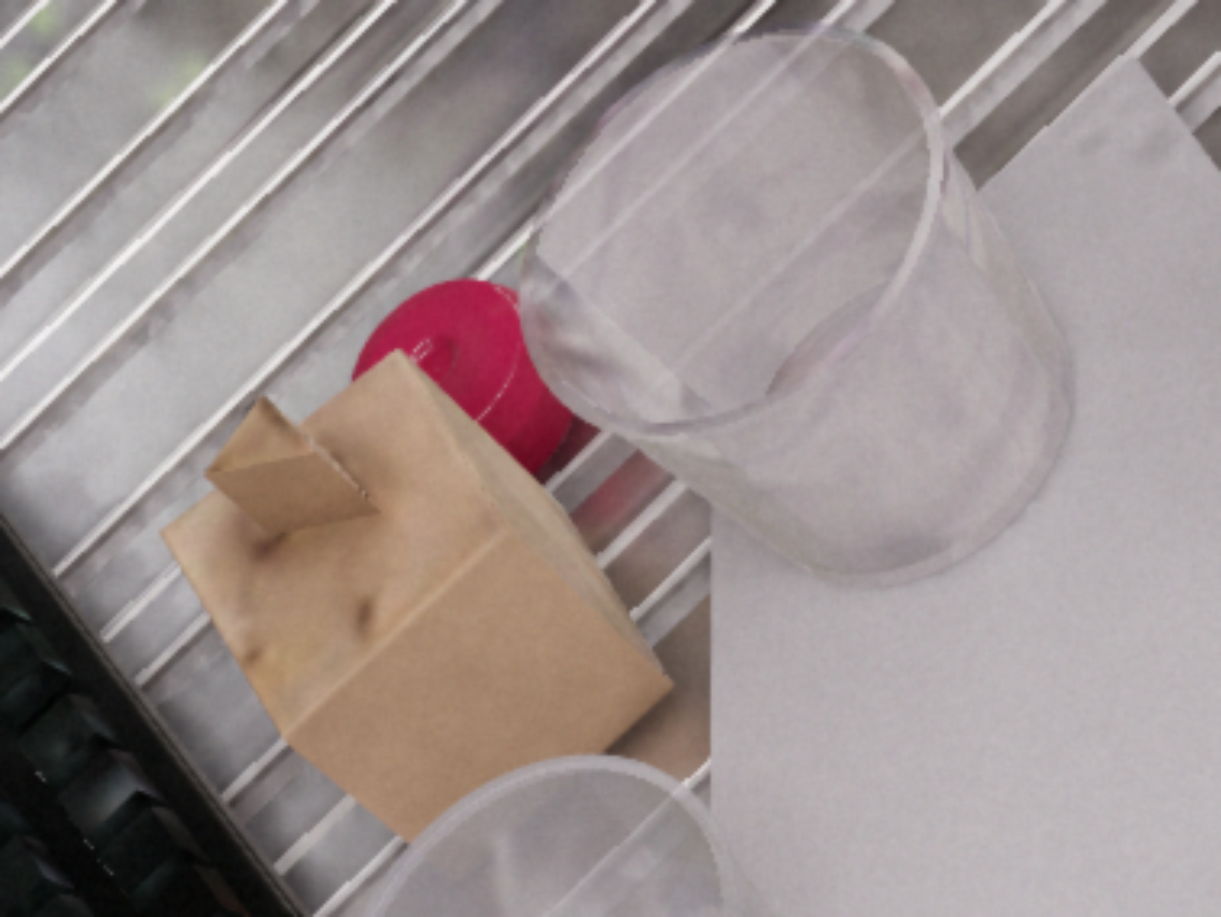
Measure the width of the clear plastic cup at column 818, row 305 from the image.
4.0 in
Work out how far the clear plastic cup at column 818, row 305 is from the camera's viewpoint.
37.4 in
